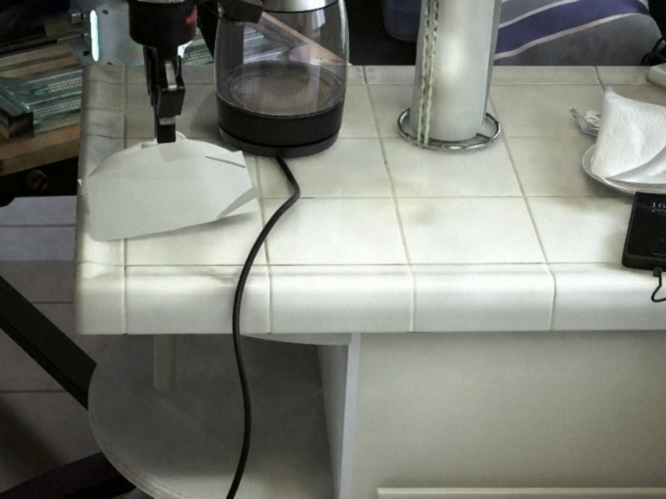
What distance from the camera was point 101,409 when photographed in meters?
2.556

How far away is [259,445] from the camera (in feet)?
8.214

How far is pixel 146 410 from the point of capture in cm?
255.9

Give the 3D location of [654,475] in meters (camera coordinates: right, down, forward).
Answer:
(0.366, 0.257, 2.376)

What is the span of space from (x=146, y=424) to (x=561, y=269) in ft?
1.893

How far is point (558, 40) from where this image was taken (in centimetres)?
357.2

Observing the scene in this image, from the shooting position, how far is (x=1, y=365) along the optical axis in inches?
148.09

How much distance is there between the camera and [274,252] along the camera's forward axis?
227.3 centimetres

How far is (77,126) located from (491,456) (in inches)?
36.64

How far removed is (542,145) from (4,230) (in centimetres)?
190.5

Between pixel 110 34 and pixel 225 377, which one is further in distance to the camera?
pixel 110 34

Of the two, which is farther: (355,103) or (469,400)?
(355,103)

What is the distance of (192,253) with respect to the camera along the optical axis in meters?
2.264

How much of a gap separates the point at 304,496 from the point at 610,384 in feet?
1.256

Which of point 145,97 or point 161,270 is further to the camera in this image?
point 145,97

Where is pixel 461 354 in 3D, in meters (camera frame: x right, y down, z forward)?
(0.141, 0.115, 2.277)

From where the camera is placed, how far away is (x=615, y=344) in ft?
7.495
